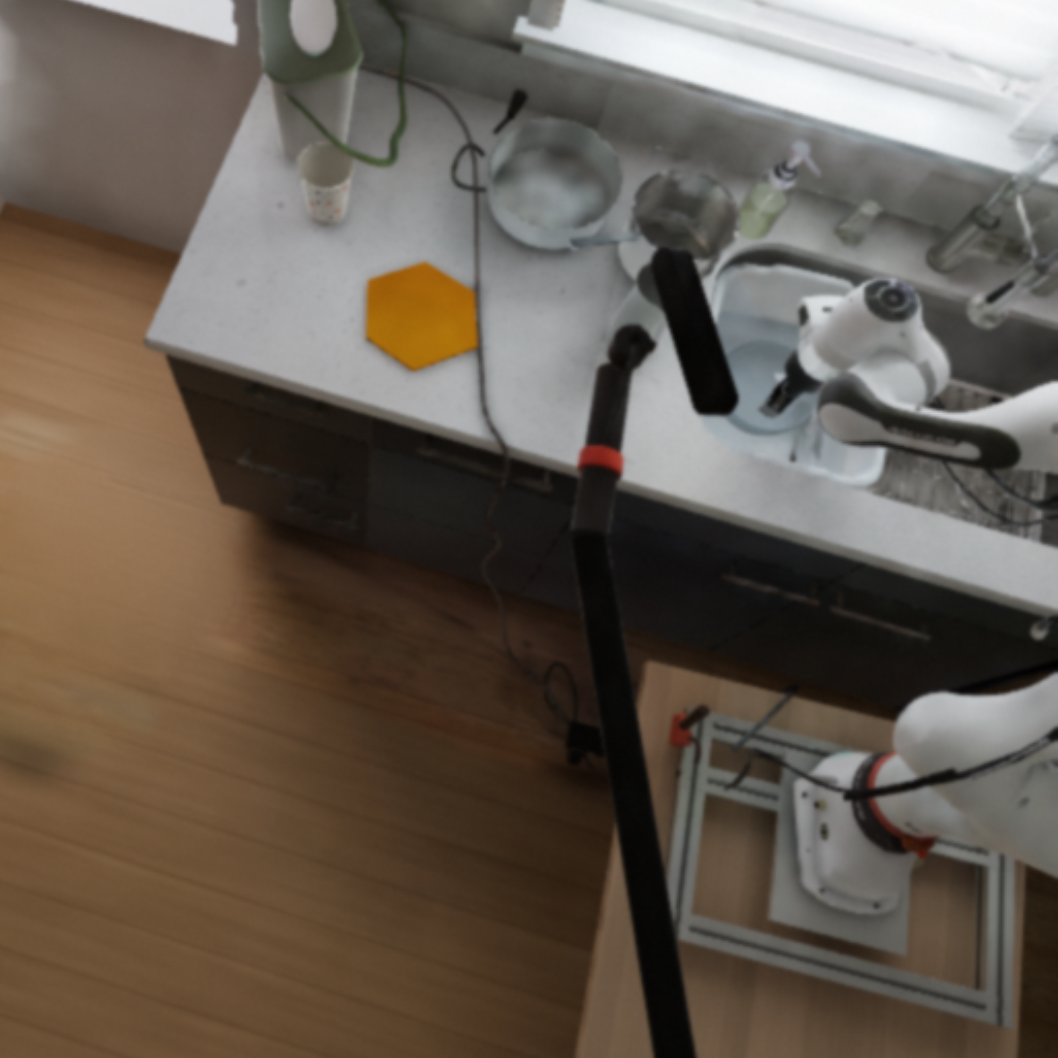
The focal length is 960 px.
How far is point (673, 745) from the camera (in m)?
1.495
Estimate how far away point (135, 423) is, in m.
2.437
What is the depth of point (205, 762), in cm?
218.3
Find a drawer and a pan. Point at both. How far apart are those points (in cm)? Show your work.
Drawer: pixel (265, 436), depth ≈ 178.6 cm
Pan: pixel (553, 172), depth ≈ 163.2 cm
Gap across the image ≈ 67.4 cm
Depth gap = 178.6 - 163.2 = 15.4 cm
Total distance = √(gap across the image² + depth gap²) = √(67.4² + 15.4²) = 69.1 cm
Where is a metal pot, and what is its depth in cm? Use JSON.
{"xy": [673, 203], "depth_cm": 158.4}
